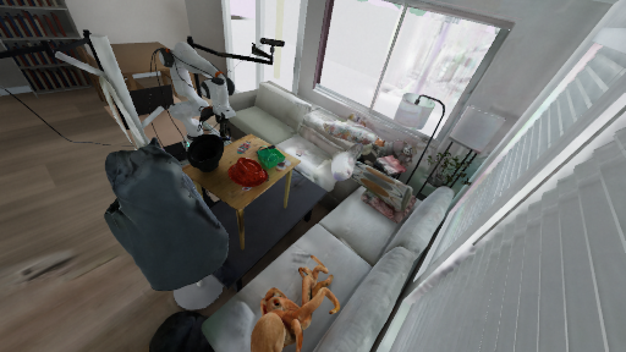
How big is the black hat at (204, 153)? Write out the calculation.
Physical size ≈ 20.0 cm
Endpoints: (187, 153), (222, 153)
Size in pixels = 222 - 187 = 35 px
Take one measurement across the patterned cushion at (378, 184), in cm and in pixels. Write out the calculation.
Physical size ≈ 55.6 cm
Endpoints: (352, 172), (409, 200)
Size in pixels = √((409 - 352)² + (200 - 172)²) = 64 px
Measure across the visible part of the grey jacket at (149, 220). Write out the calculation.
Physical size ≈ 39.9 cm
Endpoints: (118, 242), (196, 189)
Size in pixels = √((196 - 118)² + (242 - 189)²) = 94 px
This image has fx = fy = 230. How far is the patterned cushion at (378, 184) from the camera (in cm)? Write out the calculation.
Distance = focal length × physical size / size in pixels = 230 × 55.6 / 64 = 199.8 cm
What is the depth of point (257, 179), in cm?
138.7
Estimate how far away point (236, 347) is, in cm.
121.7
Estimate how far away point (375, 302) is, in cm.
114.3
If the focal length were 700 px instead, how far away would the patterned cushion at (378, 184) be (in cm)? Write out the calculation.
Distance = focal length × physical size / size in pixels = 700 × 55.6 / 64 = 608.1 cm
